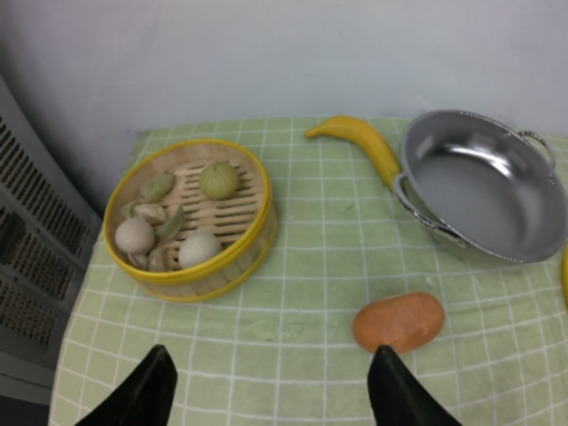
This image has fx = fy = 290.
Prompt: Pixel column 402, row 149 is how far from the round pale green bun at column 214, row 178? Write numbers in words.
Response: Nine inches.

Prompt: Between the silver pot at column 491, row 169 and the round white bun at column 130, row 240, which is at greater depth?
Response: The silver pot.

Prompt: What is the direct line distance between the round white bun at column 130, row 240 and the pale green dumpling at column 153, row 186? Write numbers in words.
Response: Four inches.

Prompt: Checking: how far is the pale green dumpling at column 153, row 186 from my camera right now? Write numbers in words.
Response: Fourteen inches.

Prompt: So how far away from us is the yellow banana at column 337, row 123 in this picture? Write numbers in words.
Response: Eighteen inches.

